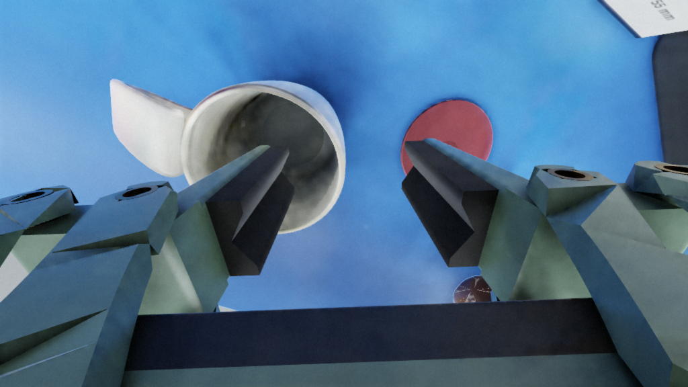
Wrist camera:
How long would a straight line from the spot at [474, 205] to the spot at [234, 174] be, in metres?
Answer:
The distance separating the spot at [474, 205] and the spot at [234, 174] is roughly 0.061 m.
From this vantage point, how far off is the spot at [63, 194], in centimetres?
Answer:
Seen from the camera, the spot at [63, 194] lies at a depth of 4.1 cm.
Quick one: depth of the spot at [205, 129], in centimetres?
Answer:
The spot at [205, 129] appears at a camera distance of 11.6 cm.
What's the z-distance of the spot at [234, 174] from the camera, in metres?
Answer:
The spot at [234, 174] appears at a camera distance of 0.063 m.
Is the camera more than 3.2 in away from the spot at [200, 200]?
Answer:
no
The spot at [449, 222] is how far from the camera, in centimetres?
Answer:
The spot at [449, 222] has a depth from the camera of 6.2 cm.
